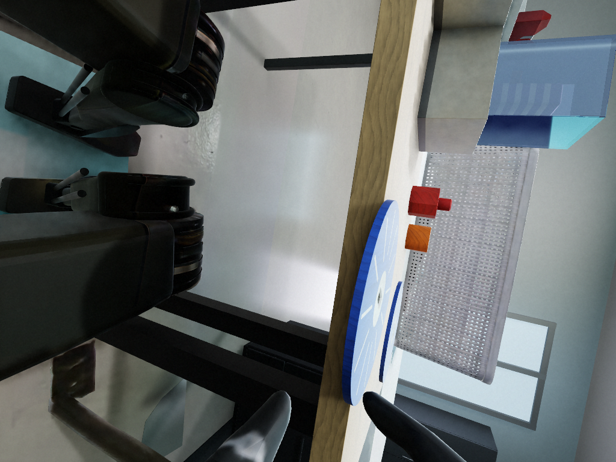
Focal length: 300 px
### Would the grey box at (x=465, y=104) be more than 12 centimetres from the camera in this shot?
Yes.

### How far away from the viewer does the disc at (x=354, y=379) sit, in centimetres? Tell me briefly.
In this image, the depth of the disc at (x=354, y=379) is roughly 13.4 centimetres.

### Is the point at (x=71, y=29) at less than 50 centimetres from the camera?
Yes.

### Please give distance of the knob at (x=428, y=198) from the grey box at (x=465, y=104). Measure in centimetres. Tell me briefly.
Between the knob at (x=428, y=198) and the grey box at (x=465, y=104), the distance is 9.3 centimetres.

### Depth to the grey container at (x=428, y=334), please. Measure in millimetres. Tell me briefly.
From the viewpoint of this photo, the grey container at (x=428, y=334) is 424 millimetres away.

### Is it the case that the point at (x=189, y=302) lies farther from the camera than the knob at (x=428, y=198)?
Yes.

